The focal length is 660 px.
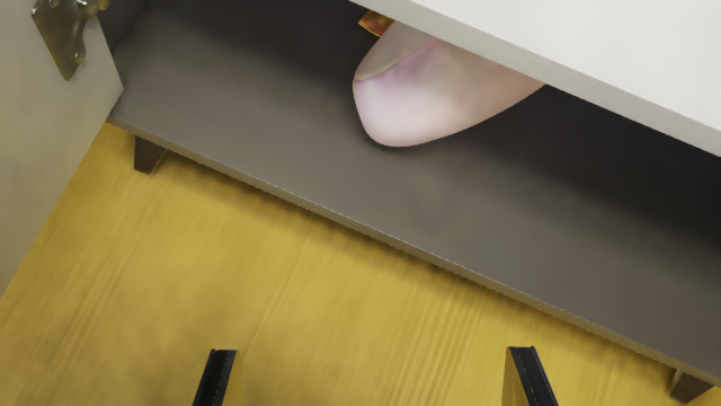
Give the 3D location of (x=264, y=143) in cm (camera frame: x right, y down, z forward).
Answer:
(-6.7, -4.1, 45.7)

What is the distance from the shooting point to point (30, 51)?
33.0 cm

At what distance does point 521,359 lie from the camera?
157 millimetres

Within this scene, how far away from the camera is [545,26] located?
0.896 feet

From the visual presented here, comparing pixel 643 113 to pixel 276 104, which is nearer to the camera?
pixel 643 113

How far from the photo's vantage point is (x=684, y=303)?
452 millimetres

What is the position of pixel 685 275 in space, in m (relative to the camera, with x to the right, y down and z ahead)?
(0.227, 0.051, 0.460)

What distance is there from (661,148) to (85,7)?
1.338 feet

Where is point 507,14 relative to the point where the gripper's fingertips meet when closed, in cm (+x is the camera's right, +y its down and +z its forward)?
(5.8, -12.1, 9.8)

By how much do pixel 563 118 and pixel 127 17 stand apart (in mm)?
328

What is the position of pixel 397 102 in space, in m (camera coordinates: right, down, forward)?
(0.022, -0.061, 0.396)

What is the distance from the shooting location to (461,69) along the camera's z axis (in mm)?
370

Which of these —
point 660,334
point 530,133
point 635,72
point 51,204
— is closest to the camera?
point 635,72

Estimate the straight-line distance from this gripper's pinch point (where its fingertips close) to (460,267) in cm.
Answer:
27.7

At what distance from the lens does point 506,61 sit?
279mm

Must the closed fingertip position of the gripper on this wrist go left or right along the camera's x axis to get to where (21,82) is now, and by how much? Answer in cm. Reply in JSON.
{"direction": "left", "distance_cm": 17.4}

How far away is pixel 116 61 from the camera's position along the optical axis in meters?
0.466

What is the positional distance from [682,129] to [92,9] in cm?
30.1

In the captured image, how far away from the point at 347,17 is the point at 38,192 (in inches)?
10.02

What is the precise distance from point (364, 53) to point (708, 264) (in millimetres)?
290

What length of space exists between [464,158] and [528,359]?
0.325m

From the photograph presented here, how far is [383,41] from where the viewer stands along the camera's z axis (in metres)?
0.421

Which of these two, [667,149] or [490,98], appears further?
[667,149]

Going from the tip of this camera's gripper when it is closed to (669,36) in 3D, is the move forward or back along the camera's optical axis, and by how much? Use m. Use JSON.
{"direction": "forward", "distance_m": 0.105}

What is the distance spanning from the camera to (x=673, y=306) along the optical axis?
0.450m

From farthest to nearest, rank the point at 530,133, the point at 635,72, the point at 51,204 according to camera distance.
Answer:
the point at 530,133, the point at 51,204, the point at 635,72

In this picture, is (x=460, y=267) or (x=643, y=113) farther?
(x=460, y=267)
